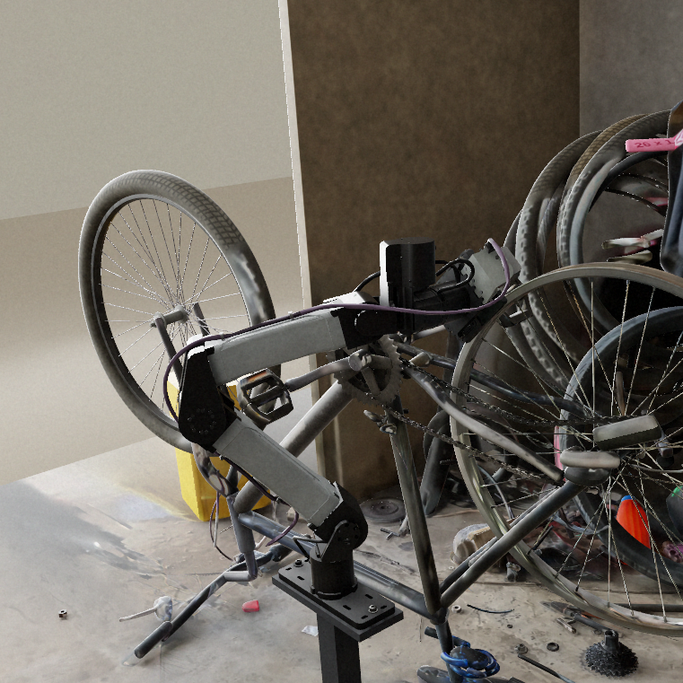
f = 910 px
The distance separating point column 447, row 67 and the black sprocket cassette near column 607, row 656 is roughly 1.57 m.
The image puts the black sprocket cassette near column 607, row 656 at a depth of 1.84 m.
A straight line from point column 578, row 502 to point column 513, row 252 would be 0.61 m long.
The Euclidean distance from point column 97, row 486 to point column 599, row 571 measures 1.54 m.
Of point column 513, row 252 and point column 97, row 486, the camera is farther from point column 97, row 486.
Checking point column 284, row 533 against point column 447, row 67, the farther from the camera turns out to be point column 447, row 67.
Judging by eye, point column 223, row 485 is 2.03 m from the camera.
In this image, the depth of point column 599, row 571 is roughly 2.20 m.
